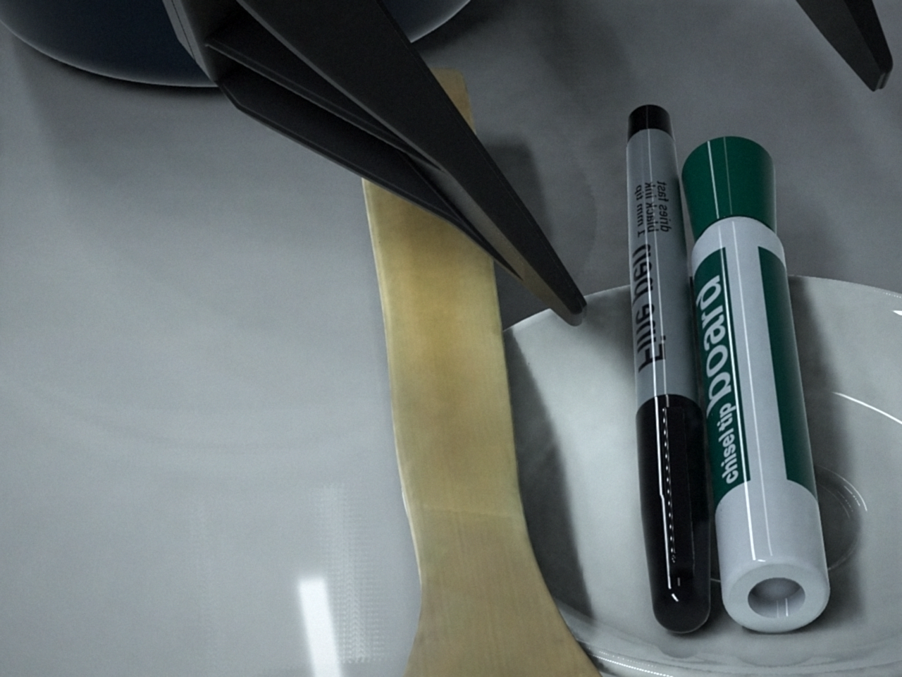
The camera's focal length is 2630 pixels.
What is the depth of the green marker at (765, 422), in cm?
44.3
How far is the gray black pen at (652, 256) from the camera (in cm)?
49.9
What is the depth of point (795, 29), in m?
0.633
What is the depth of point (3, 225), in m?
0.569
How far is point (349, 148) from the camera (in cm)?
46.4
